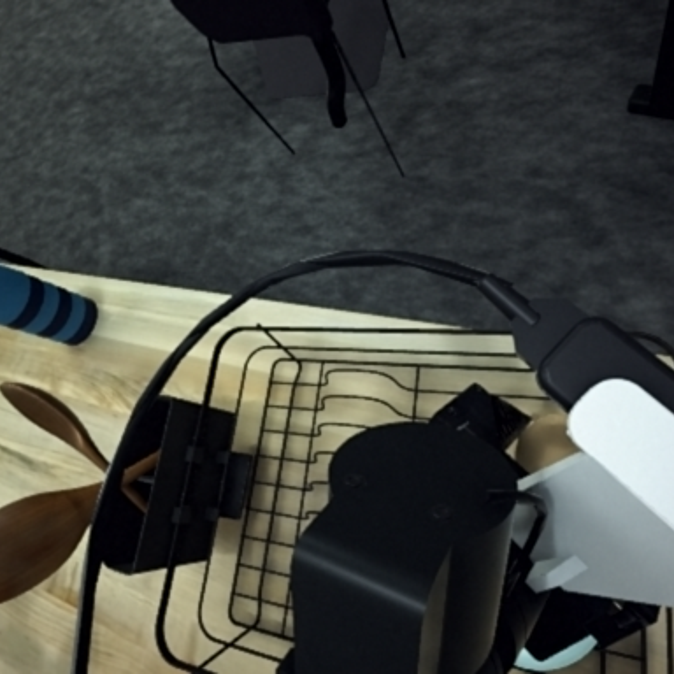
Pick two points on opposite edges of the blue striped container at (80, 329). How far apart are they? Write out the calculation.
Actual size ≈ 6.8 cm
Endpoints: (74, 345), (92, 300)
Apparent size = sqrt((92 - 74)^2 + (345 - 300)^2) = 48 px
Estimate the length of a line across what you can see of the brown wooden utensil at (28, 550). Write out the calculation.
Actual size ≈ 6.5 cm
Endpoints: (2, 505), (45, 580)
Apparent size = sqrt((45 - 2)^2 + (580 - 505)^2) = 86 px
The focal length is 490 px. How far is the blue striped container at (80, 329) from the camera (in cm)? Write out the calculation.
Depth = focal length * actual size / apparent size = 490 * 6.8 / 48 = 69.4 cm
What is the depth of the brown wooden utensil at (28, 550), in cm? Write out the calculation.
Depth = focal length * actual size / apparent size = 490 * 6.5 / 86 = 37.0 cm
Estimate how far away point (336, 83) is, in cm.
125.6
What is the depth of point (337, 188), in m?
1.70
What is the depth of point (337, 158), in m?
1.73
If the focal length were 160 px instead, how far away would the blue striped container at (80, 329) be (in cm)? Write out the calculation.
Depth = focal length * actual size / apparent size = 160 * 6.8 / 48 = 22.7 cm
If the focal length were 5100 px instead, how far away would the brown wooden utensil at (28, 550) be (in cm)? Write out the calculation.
Depth = focal length * actual size / apparent size = 5100 * 6.5 / 86 = 385.5 cm
